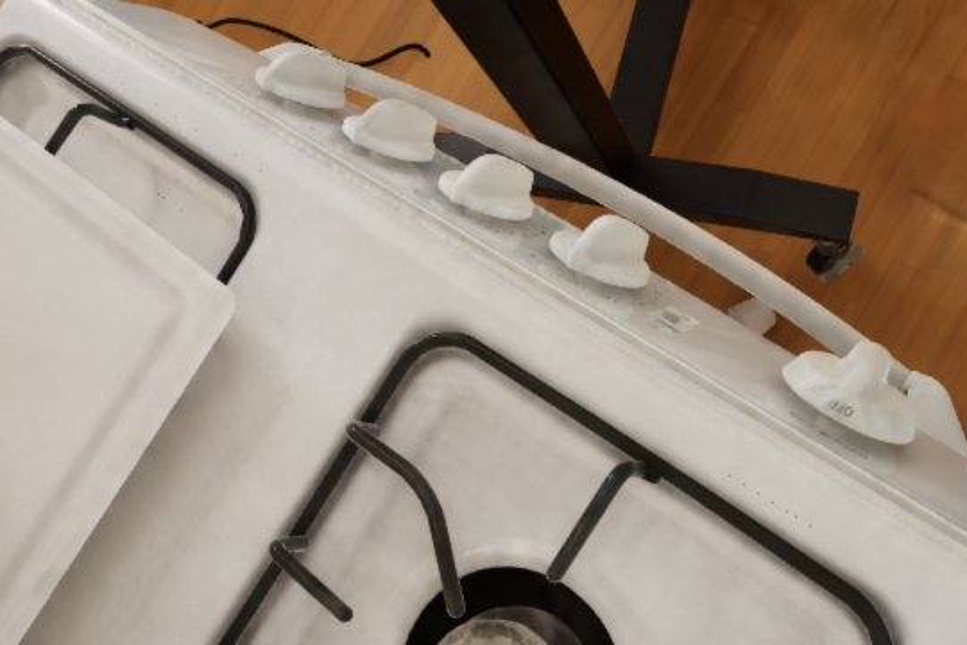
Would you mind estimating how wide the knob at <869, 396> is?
roughly 50 mm
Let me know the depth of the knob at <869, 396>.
roughly 363 mm
